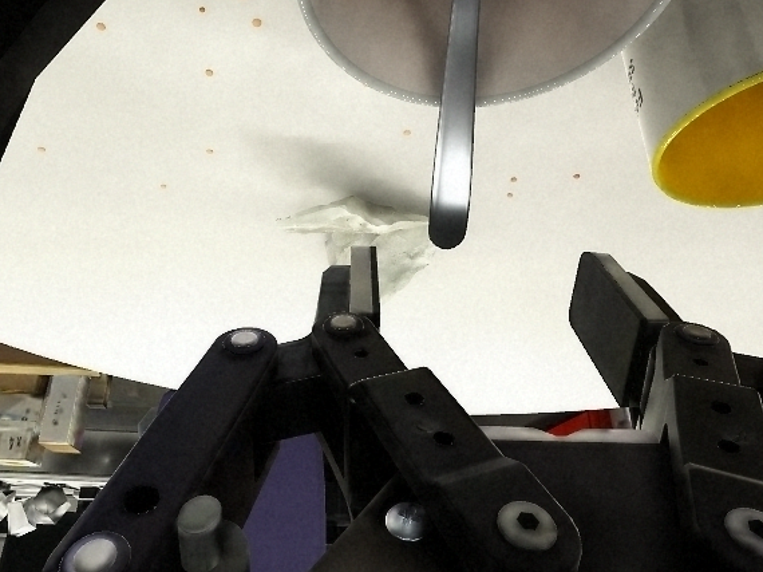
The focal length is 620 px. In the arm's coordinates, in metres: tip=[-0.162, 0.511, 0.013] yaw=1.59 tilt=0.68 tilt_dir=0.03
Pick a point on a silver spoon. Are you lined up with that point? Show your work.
Silver spoon: pixel (461, 63)
Spot straight below the gripper: (464, 200)
Gap right in the image: about -0.003 m
Gap up in the image: about 0.025 m
Image right, in the arm's axes = (cos(yaw), sin(yaw)) = (cos(1.59), sin(1.59)) = (-0.019, 1.000)
Image up, in the arm's axes = (-sin(yaw), cos(yaw)) = (-1.000, -0.019)
Move = gap right * image right + gap up * image up = -0.003 * (-0.019, 1.000) + 0.025 * (-1.000, -0.019) = (-0.025, -0.003) m
Goal = tip + move = (-0.162, 0.511) + (-0.025, -0.003) = (-0.187, 0.508) m
Length of the move = sqrt((-0.025)^2 + (-0.003)^2) = 0.025 m
Lined up (within 0.02 m)? 0.025 >= 0.02, so no
